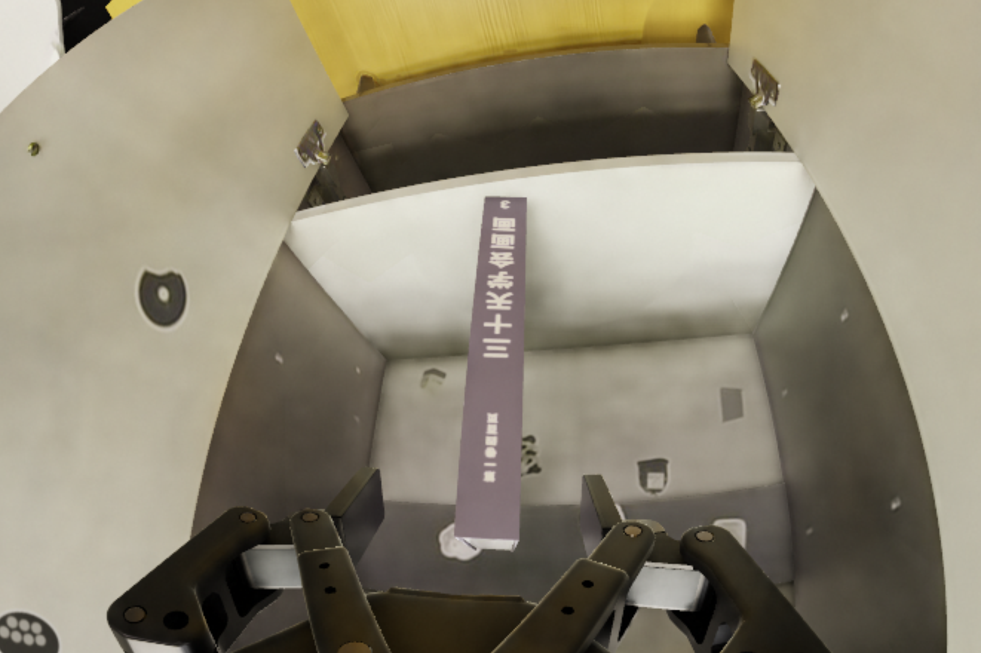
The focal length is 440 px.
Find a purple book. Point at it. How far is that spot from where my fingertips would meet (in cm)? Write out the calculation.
Where the fingertips would meet: at (481, 487), depth ≈ 15.5 cm
Purple book: at (481, 499), depth ≈ 22.5 cm
Forward = object depth − fingertip depth = 22.5 − 15.5 = 7.0 cm
Right of the fingertips ≈ -0.6 cm
Down from the fingertips ≈ 3.4 cm
Distance = √(forward² + right² + down²) = √(7.0² + (-0.6)² + 3.4²) = 7.8 cm
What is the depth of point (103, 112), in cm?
16.3
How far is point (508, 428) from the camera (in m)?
0.247
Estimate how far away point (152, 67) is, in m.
0.195
